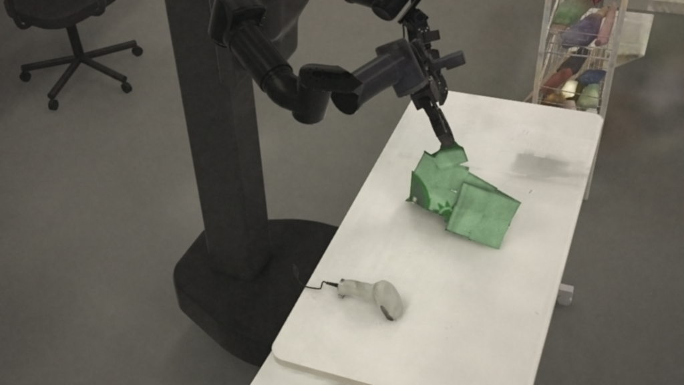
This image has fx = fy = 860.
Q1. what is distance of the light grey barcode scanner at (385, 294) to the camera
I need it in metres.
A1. 2.04 m.

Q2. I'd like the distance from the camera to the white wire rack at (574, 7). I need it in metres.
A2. 3.27 m.

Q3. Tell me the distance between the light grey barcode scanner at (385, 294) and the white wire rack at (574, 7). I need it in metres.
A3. 1.74 m.

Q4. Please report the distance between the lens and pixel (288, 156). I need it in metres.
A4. 3.85 m.

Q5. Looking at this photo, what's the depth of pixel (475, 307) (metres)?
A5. 2.08 m.

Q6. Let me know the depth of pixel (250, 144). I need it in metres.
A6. 2.56 m.

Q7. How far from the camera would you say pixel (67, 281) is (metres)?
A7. 3.32 m.

